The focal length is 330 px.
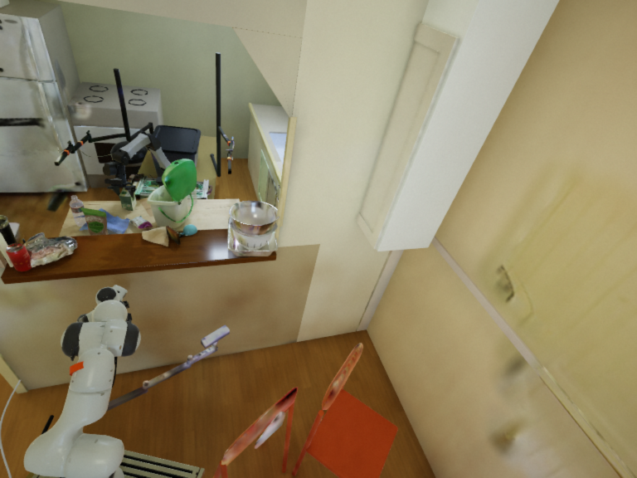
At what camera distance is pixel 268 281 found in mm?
2092

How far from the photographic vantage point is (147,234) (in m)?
1.798

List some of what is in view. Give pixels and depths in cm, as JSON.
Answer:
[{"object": "wall cupboard door", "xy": [430, 80], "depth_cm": 130.1}, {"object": "bin", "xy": [182, 182], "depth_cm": 191.9}, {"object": "red-orange chair", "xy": [335, 441], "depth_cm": 173.6}, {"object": "steel bowl", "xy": [264, 218], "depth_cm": 189.3}]

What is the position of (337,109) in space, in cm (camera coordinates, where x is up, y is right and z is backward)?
(57.8, 8.4, -148.5)

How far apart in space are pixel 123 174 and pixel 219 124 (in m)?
0.869

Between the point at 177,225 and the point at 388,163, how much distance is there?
1.353 metres

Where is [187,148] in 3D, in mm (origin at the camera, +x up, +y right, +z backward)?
(724, -1041, -2641)

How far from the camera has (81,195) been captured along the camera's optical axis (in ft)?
11.594

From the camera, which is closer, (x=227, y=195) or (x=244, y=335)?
(x=244, y=335)

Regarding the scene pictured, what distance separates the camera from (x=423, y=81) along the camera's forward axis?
1352mm

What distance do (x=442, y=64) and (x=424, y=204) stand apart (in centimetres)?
63.9

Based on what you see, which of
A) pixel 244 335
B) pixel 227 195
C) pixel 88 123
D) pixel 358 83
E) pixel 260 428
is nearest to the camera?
pixel 260 428

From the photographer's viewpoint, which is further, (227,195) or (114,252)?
(227,195)

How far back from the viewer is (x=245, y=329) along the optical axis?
2341 mm

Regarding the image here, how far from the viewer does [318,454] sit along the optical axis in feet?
5.504

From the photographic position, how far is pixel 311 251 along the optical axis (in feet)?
6.678

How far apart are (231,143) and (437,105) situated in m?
1.526

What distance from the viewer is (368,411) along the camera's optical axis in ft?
6.204
